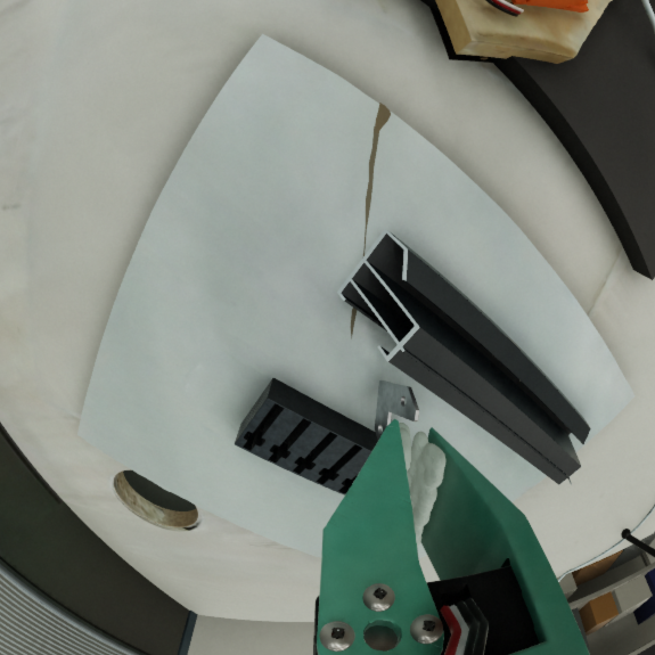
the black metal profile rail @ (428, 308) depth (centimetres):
15
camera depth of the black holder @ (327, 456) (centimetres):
17
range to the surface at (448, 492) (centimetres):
8
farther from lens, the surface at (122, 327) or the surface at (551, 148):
surface at (122, 327)
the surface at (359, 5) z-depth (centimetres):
10
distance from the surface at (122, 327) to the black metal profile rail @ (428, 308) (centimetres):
15
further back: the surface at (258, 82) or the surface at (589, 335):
surface at (589, 335)
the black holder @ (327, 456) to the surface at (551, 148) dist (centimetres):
19
